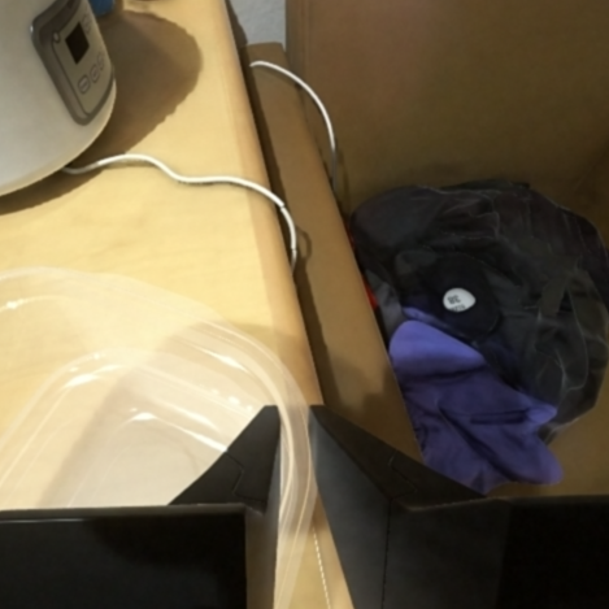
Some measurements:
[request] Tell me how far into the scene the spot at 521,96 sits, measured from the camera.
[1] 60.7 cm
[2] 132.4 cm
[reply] [1] 60.7 cm
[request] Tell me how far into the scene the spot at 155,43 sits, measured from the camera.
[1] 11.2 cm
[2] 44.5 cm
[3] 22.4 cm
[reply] [2] 44.5 cm
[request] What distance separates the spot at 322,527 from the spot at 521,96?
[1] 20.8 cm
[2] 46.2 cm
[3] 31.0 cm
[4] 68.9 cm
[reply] [4] 68.9 cm
